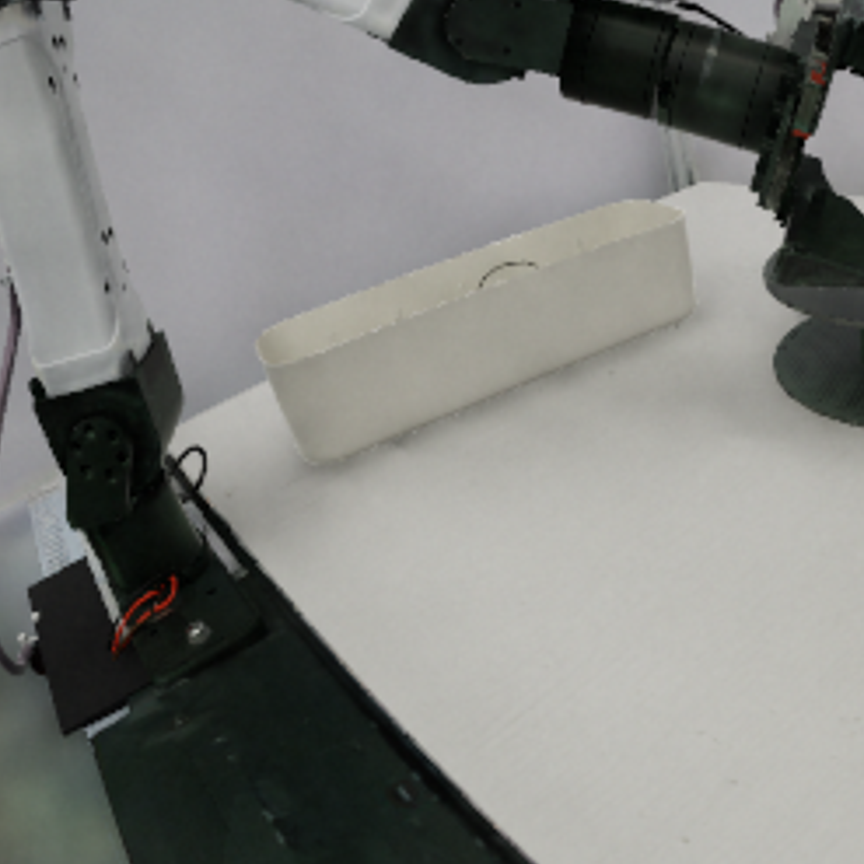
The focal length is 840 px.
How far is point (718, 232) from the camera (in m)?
0.823
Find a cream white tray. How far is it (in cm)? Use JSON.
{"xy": [341, 365], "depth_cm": 54.1}
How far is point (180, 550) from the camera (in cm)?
45.6
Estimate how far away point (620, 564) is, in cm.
40.5
